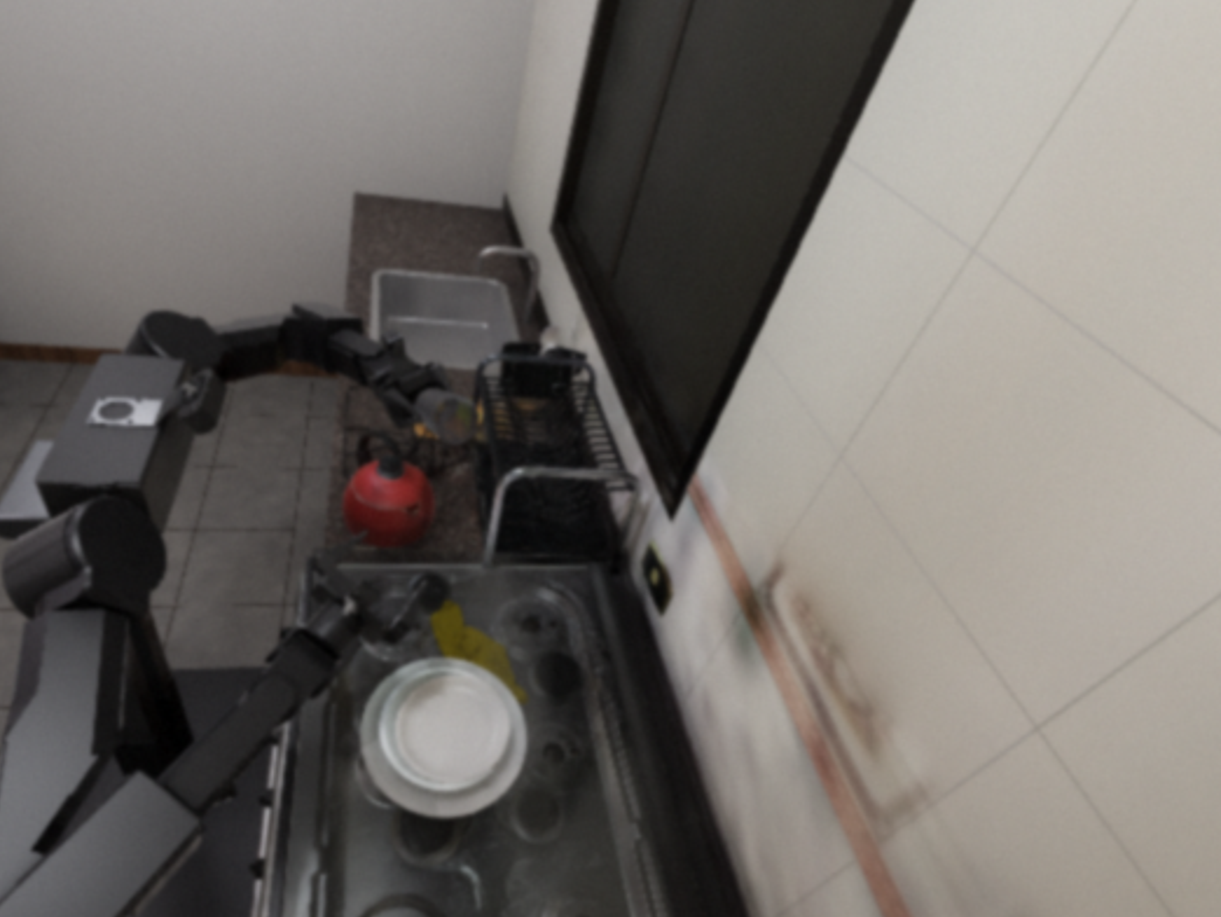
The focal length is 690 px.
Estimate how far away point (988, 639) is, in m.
0.60
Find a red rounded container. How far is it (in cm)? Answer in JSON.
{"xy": [387, 522], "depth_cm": 133.9}
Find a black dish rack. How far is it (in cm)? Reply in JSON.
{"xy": [555, 373], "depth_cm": 159.1}
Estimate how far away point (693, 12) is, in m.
1.27
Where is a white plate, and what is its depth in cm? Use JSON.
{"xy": [483, 798], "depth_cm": 94.6}
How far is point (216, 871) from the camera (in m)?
1.47
